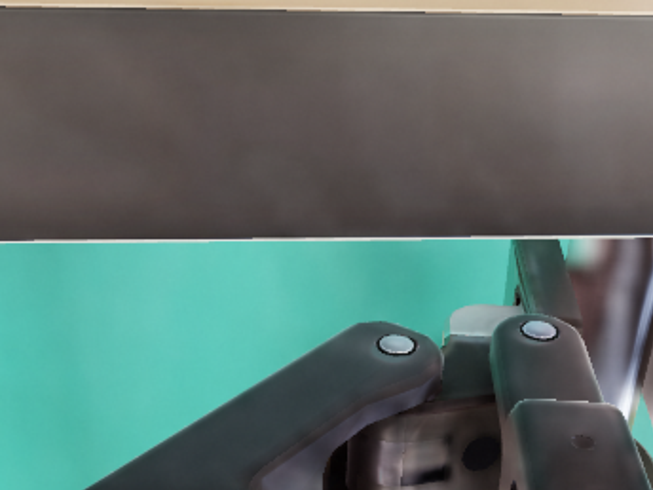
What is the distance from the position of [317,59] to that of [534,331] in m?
0.05

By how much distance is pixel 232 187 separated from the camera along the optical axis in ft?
0.32

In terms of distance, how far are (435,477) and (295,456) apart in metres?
0.03

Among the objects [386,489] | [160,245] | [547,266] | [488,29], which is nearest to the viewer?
[488,29]

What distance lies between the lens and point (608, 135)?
0.315ft

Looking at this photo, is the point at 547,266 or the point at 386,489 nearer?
the point at 386,489

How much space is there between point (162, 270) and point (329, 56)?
0.15 m

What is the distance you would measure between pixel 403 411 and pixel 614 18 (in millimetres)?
53

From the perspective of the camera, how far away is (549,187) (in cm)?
9.9

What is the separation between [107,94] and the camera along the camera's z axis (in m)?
0.09

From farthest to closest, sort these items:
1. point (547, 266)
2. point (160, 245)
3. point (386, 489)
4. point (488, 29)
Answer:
1. point (160, 245)
2. point (547, 266)
3. point (386, 489)
4. point (488, 29)

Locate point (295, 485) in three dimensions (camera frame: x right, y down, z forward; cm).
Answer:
(-0.3, 2.5, 10.3)

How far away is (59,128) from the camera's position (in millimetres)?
94

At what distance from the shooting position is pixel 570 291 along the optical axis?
0.460ft

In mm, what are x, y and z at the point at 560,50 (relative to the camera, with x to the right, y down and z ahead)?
(22, -18, 91)

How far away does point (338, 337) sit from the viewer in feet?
0.40

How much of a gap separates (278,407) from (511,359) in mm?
30

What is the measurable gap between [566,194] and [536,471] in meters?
0.03

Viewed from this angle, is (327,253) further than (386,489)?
Yes

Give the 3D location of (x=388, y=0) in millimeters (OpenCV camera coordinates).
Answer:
(6, -23, 90)

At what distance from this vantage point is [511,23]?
89 mm

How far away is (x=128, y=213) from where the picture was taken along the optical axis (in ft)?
0.33
